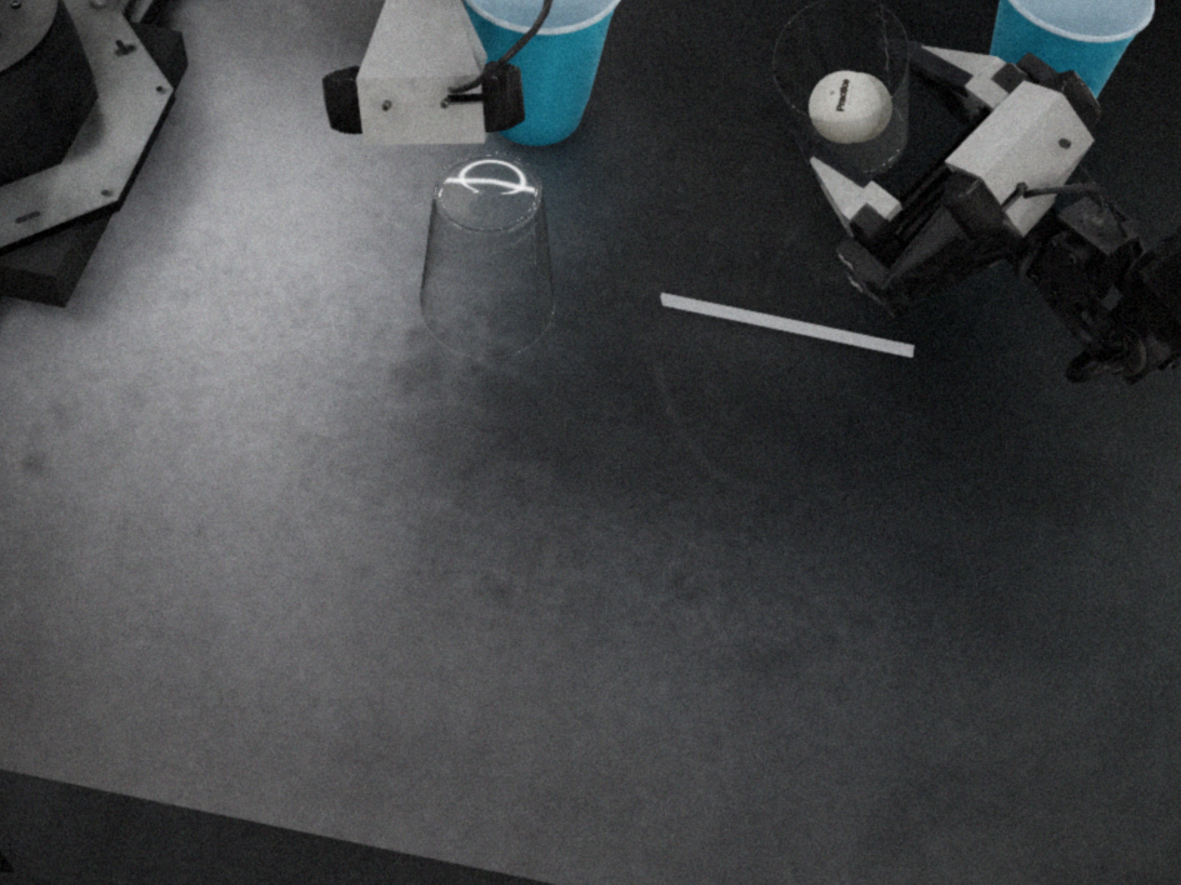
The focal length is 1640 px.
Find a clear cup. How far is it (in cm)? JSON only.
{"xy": [474, 213], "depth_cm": 82.7}
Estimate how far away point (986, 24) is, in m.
1.095
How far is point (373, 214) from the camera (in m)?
0.940
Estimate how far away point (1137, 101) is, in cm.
106.6
